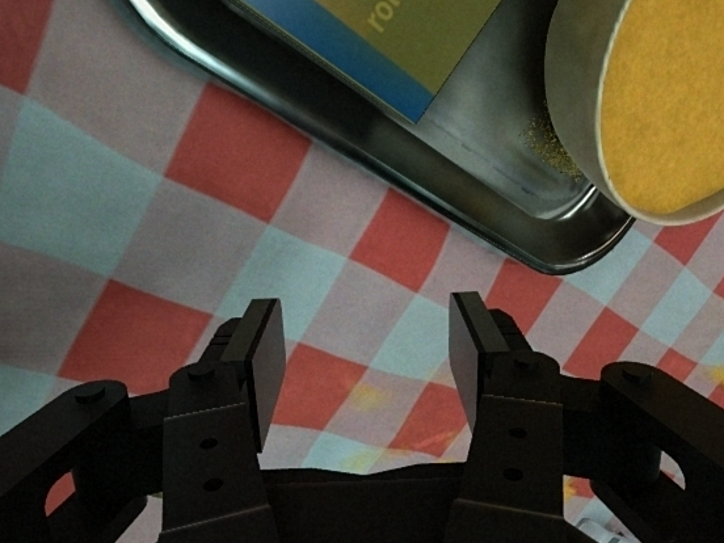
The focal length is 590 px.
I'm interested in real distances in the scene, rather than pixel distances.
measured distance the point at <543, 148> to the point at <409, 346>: 11 cm
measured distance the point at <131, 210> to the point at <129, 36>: 5 cm
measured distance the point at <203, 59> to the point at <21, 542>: 13 cm
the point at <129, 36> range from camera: 17 cm
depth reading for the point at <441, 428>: 31 cm
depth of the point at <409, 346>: 28 cm
